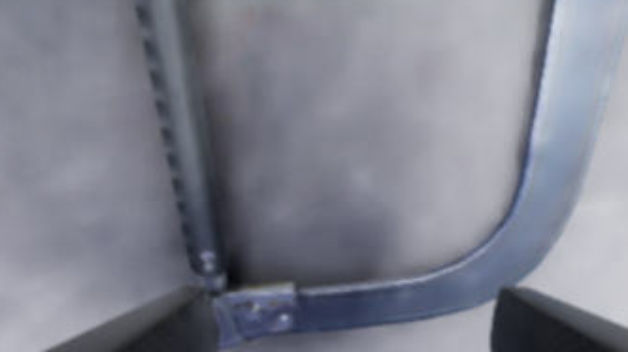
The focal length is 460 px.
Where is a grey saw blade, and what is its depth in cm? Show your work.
Pixel: (172, 53)
Endpoints: (151, 76), (197, 66)
Size in the image = √((197 - 151)² + (76 - 66)²) = 47 px
Physical size ≈ 1.0 cm
Distance = focal length × physical size / size in the image = 460 × 1.0 / 47 = 9.8 cm
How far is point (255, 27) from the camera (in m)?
0.10
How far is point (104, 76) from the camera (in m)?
0.11
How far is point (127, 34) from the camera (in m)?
0.10
